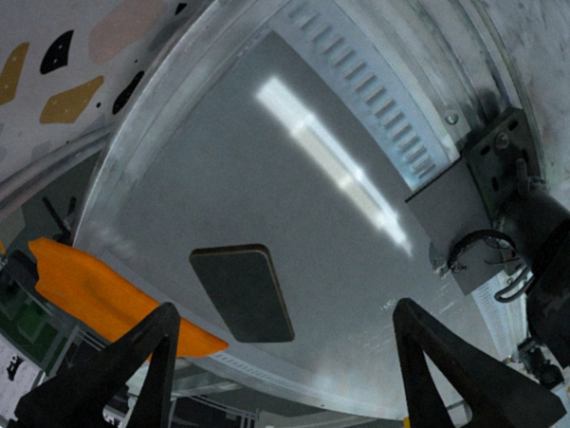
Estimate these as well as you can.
- I need the actual distance from the phone at (x=243, y=309) to point (x=427, y=7), not the on-screen one. (in millimetres) Digits only.
= 310
- Is the orange cloth at (x=85, y=277) set back farther from the camera than point (x=466, y=218)?
= yep
- Determine whether the phone at (x=243, y=309) is positioned at a distance of less than 150 mm from the camera.
= nope
- distance the orange cloth at (x=85, y=277) and point (x=148, y=382)
(in millimetres) Digits only.
= 285
- What's the depth to point (x=497, y=62) (millimetres)? Digits only.
= 120
- I'd like the distance from the camera to point (x=148, y=382). (in millimetres) Digits only.
= 77
- Need the farther of point (x=116, y=282) and point (x=551, y=289) from the camera.
= point (x=116, y=282)
